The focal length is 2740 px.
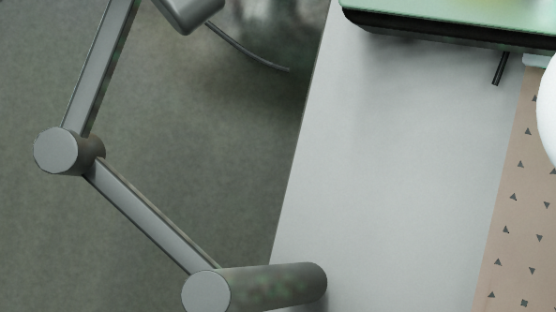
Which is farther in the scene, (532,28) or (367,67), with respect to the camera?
(367,67)

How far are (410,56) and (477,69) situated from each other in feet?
0.174

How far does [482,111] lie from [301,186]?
0.495ft

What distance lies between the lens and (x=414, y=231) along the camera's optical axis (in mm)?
2099

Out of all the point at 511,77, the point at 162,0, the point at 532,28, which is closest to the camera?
the point at 162,0

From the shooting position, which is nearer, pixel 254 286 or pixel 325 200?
pixel 254 286

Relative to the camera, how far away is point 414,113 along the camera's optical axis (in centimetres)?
210.1

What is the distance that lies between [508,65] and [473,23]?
0.133 meters

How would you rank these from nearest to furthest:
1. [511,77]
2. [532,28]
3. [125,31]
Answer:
[125,31]
[532,28]
[511,77]

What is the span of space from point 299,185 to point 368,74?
0.101 meters

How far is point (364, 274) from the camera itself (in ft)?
6.904

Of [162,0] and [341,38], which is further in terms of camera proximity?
[341,38]

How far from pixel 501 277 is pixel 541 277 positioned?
0.100 feet

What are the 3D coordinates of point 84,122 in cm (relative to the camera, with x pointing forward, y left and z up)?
(173.7, 12.3, 2.1)

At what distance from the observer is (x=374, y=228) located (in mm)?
2104

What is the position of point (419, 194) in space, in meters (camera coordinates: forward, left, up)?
(2.099, -0.109, -0.029)

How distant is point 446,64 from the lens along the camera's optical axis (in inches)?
82.63

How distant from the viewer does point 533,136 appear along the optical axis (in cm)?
207.5

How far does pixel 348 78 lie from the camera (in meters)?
2.110

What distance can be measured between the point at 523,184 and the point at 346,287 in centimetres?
15.8

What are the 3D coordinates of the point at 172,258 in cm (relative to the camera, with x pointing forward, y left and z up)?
(175.7, 6.7, -6.6)

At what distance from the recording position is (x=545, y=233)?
2072 mm

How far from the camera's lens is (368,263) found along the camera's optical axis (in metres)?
2.104
